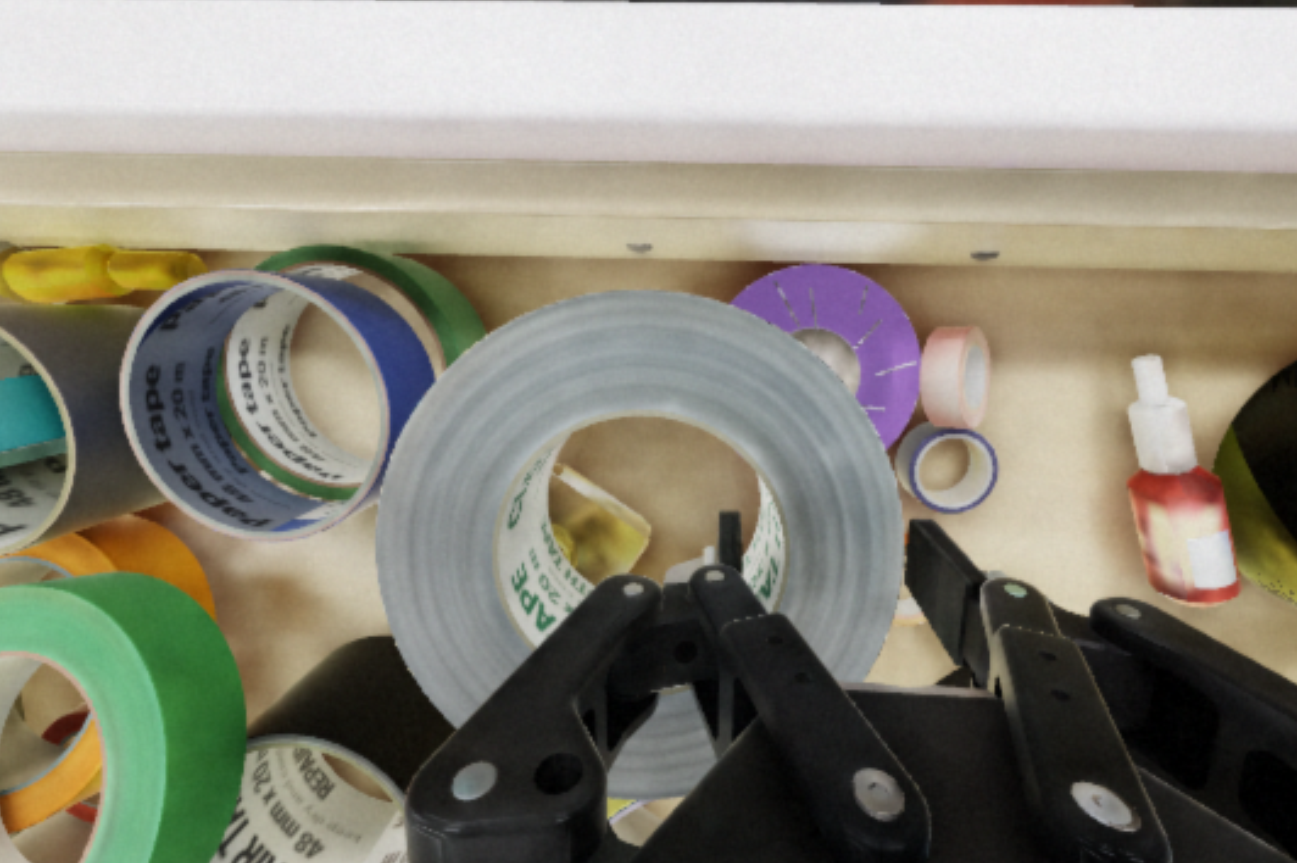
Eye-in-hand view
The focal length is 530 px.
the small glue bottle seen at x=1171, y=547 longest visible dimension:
9 cm
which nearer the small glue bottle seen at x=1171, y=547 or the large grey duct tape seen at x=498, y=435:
the large grey duct tape
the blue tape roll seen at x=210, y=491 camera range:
17 cm
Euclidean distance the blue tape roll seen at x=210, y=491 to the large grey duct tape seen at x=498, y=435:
11 cm
